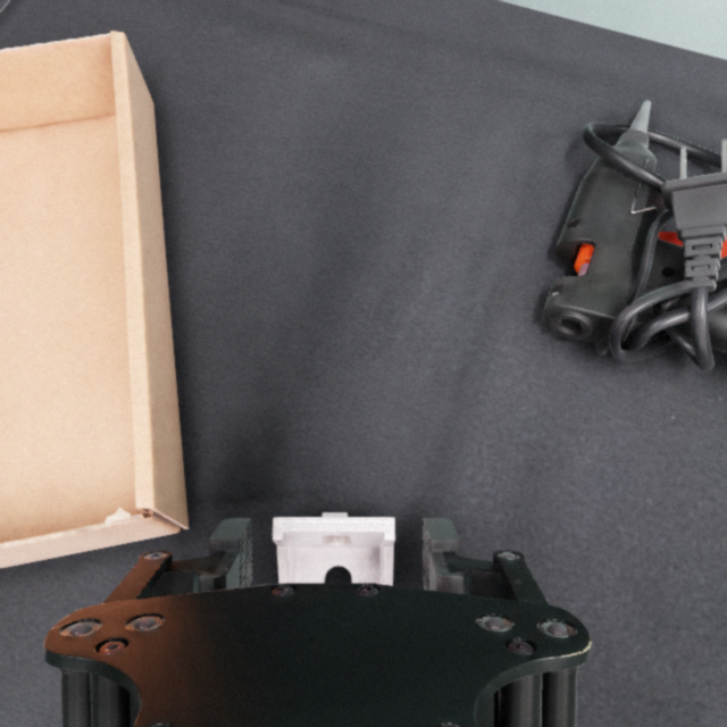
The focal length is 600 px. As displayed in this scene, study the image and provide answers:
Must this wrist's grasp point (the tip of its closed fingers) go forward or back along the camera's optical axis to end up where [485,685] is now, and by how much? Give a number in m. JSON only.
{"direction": "back", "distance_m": 0.083}

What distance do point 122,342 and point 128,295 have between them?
43mm

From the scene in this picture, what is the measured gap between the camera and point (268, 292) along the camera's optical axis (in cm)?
24.8

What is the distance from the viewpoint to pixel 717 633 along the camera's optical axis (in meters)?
0.197

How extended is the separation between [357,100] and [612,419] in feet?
0.614

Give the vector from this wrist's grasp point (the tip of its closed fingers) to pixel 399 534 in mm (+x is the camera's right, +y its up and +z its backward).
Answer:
(20, -6, -41)

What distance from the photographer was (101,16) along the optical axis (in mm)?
311

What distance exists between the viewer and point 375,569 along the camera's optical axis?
0.199m

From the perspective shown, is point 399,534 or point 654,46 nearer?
point 399,534

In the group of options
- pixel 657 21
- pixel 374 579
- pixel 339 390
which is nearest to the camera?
pixel 374 579

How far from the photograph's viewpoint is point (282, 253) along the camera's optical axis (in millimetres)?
255

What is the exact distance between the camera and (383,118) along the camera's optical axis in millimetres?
285

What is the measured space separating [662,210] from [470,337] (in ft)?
0.293

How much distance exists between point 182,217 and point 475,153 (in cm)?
13.5

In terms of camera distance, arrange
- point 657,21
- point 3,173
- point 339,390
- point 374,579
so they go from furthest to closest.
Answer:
point 657,21
point 3,173
point 339,390
point 374,579

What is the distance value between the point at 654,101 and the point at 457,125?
9.8 centimetres

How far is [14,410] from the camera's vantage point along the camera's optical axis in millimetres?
226

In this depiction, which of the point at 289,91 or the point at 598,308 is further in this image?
the point at 289,91

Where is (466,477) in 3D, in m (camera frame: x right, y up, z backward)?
(0.037, -0.041, -0.217)

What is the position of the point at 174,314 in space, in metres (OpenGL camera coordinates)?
(-0.076, 0.020, -0.244)

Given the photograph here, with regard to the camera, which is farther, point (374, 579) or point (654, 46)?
point (654, 46)

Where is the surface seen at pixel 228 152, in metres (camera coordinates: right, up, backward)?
(-0.062, 0.096, -0.276)

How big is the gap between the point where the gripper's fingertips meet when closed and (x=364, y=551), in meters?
0.035

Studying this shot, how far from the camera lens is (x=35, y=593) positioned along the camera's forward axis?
0.202 m

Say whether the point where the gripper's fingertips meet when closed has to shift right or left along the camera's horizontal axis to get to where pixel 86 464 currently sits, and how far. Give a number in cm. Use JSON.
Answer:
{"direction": "left", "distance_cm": 9.2}

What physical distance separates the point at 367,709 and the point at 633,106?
0.299m

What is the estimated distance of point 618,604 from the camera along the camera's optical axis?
0.201 metres
